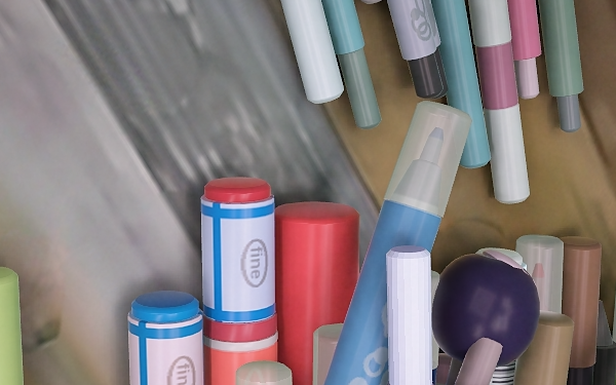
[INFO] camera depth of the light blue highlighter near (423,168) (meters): 0.23
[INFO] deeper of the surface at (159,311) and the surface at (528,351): surface at (528,351)
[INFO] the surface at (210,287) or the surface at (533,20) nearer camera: surface at (210,287)
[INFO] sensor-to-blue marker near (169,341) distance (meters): 0.23
